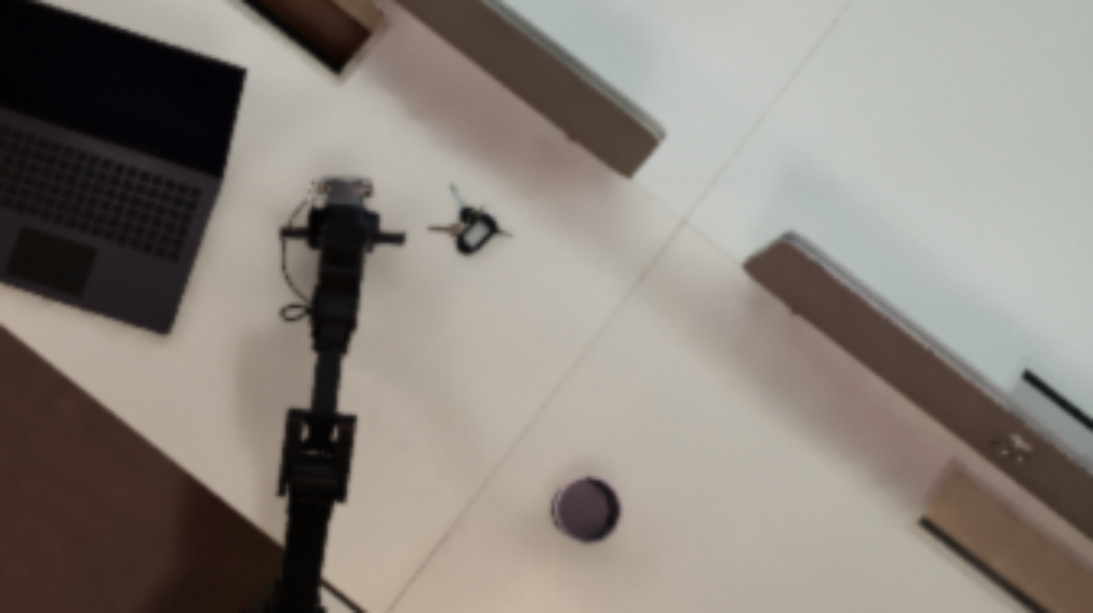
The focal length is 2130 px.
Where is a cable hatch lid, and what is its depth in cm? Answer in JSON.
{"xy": [968, 510], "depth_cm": 300.3}
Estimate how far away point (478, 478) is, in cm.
294.7
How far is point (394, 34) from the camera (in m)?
3.06
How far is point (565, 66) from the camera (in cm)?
272.4
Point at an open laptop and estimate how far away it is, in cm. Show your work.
Pixel: (134, 167)
Edges: (39, 295), (125, 29)
Size in pixels = sqrt((125 - 39)^2 + (295 - 29)^2) = 280 px
Real size: about 39.9 cm
Depth = focal length * real size / size in pixels = 2130 * 39.9 / 280 = 303.5 cm
